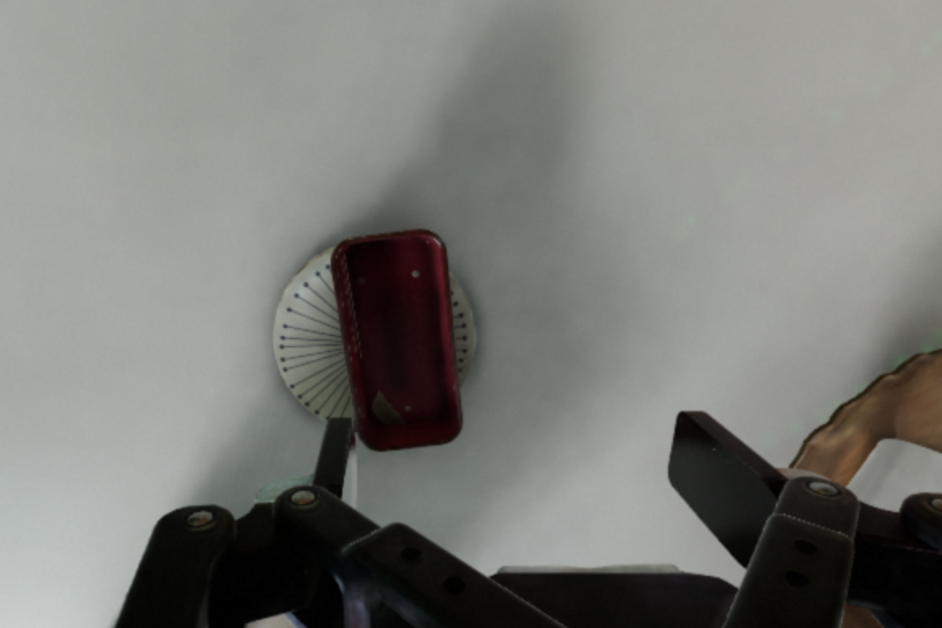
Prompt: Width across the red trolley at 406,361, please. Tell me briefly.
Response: The estimated width of the red trolley at 406,361 is 1.9 inches.

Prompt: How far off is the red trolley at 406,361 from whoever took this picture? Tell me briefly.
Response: The camera sees the red trolley at 406,361 at a depth of 11.0 inches.

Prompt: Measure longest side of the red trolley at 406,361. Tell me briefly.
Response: The maximum extent of the red trolley at 406,361 is roughly 3.9 inches.

